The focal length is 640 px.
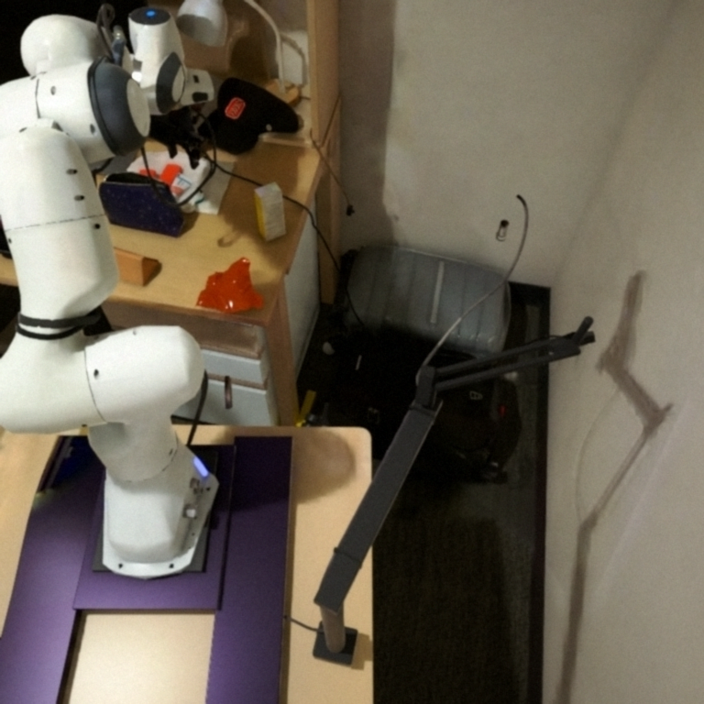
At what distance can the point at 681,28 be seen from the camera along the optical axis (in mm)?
1338

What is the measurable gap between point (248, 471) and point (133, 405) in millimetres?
378

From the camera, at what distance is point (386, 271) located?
6.957 ft

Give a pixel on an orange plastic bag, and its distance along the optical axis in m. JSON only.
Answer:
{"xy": [236, 282], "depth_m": 1.358}

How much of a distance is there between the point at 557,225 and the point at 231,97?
3.513 ft

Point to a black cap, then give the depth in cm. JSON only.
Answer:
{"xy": [260, 109], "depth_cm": 159.6}

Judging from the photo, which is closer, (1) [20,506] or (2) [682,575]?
(2) [682,575]

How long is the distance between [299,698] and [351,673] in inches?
3.31

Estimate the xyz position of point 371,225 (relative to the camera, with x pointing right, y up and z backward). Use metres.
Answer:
(0.067, 0.431, -2.182)

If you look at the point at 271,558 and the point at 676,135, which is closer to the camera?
the point at 271,558

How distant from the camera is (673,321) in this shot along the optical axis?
3.703ft

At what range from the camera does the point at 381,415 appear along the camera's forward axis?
1.827m

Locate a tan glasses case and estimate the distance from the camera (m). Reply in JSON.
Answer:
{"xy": [143, 271], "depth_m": 1.363}

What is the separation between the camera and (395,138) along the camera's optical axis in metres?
1.874

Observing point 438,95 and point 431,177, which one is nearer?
point 438,95

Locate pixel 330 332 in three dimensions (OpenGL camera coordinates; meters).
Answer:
(-0.076, 0.070, -2.267)

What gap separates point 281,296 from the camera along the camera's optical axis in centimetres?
151.5

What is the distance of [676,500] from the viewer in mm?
999

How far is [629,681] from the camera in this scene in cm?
106.4

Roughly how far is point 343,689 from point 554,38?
58.52 inches
